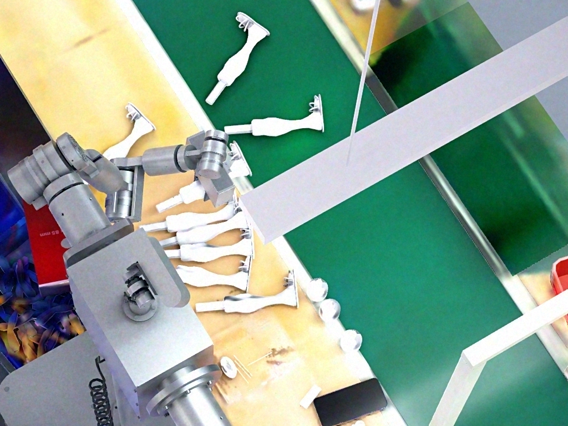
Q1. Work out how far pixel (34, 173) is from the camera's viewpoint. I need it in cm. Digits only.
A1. 393

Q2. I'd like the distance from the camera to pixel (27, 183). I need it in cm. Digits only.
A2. 394

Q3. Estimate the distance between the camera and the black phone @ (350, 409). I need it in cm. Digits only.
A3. 431

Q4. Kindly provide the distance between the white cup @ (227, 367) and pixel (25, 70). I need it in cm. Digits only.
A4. 87

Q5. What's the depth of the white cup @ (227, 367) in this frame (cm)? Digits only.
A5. 433

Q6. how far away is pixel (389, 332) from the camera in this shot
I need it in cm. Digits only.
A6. 439

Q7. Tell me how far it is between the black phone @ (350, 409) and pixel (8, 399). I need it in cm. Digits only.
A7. 89

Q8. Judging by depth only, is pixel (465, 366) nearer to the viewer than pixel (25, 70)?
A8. yes

